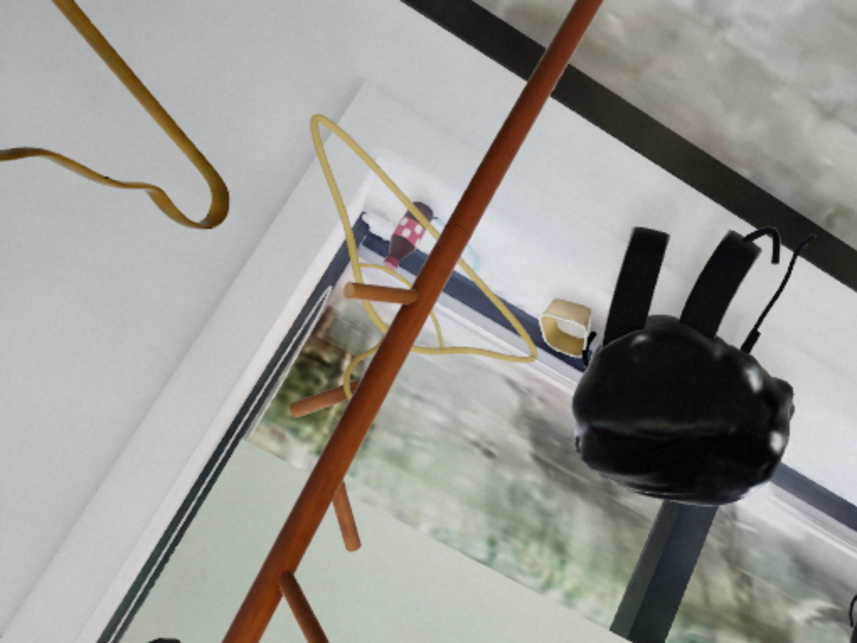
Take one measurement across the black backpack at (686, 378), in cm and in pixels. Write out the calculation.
Actual size ≈ 41.5 cm
Edge pixels: (671, 501), (699, 274)
Size in the image = sqrt((699 - 671)^2 + (501 - 274)^2) = 229 px
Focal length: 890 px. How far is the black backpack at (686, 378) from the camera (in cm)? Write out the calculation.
Distance = focal length * actual size / size in the image = 890 * 41.5 / 229 = 161.3 cm
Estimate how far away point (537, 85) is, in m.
1.09
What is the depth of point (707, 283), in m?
1.63
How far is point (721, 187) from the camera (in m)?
1.81
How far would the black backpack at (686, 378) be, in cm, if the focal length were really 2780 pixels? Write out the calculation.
Distance = focal length * actual size / size in the image = 2780 * 41.5 / 229 = 503.8 cm
